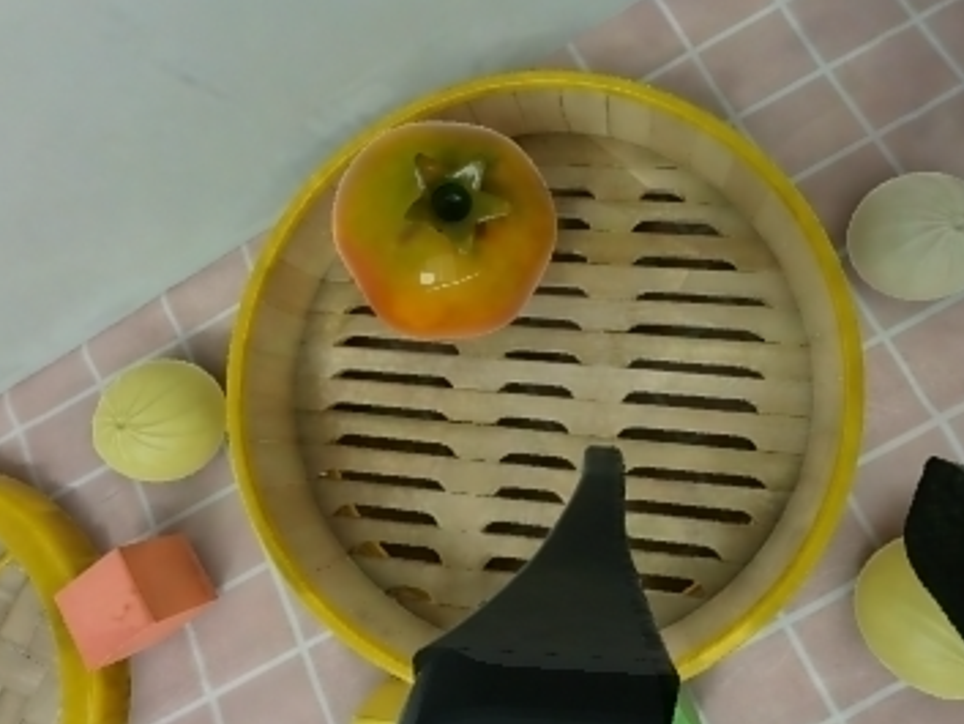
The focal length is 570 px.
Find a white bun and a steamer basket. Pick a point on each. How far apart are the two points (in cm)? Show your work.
White bun: pixel (913, 260), depth ≈ 21.3 cm
Steamer basket: pixel (277, 310), depth ≈ 22.7 cm
Difference in the image plane ≈ 24.6 cm
Depth difference = 22.7 − 21.3 = 1.4 cm
Total distance = √(difference in the image plane² + depth difference²) = √(24.6² + 1.4²) = 24.6 cm
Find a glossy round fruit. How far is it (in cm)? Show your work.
Pixel: (424, 271)
Opposite edges: (333, 230), (557, 230)
Span in the image = 557 − 333 = 224 px
Actual span ≈ 7.1 cm
Distance from the camera = focal length × actual span ÷ span in the image = 570 × 7.1 ÷ 224 = 18.1 cm
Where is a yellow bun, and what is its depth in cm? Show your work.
Pixel: (162, 433)
Opposite edges: (159, 361), (159, 480)
Span in the image = 480 − 361 = 119 px
Actual span ≈ 5.2 cm
Distance from the camera = focal length × actual span ÷ span in the image = 570 × 5.2 ÷ 119 = 24.9 cm
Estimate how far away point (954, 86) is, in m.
0.254
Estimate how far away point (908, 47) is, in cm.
26.1
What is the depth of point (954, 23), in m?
0.260
